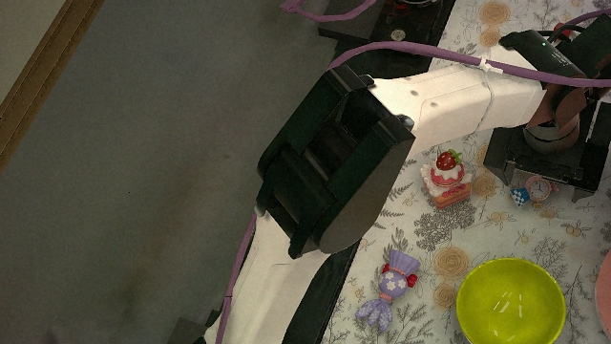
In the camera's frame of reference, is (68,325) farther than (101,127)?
No

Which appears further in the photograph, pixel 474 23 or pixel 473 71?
pixel 474 23

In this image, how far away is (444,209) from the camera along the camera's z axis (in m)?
1.21

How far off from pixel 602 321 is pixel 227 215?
45.3 centimetres

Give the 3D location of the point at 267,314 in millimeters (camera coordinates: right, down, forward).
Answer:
(-33, 126, 906)

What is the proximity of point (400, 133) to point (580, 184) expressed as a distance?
15.02 inches

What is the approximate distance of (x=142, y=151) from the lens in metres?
1.31

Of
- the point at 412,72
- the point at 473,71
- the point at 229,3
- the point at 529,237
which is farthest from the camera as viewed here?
the point at 229,3

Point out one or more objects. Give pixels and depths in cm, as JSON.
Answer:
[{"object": "purple toy figurine", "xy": [400, 270], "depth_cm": 114.6}, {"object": "cake slice plastic toy", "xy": [453, 186], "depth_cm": 118.5}, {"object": "lime green bowl", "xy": [495, 306], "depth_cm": 112.9}]

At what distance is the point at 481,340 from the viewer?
110.3cm

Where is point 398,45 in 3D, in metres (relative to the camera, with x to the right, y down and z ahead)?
(0.079, -0.108, 0.871)

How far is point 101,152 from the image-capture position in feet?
4.31

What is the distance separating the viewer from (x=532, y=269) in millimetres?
1101

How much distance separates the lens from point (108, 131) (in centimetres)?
132.9

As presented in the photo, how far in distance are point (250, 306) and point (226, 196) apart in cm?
36.6

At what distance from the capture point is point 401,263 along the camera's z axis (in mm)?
1148

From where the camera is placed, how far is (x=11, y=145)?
4.440 ft

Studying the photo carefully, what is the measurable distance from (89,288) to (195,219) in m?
0.15
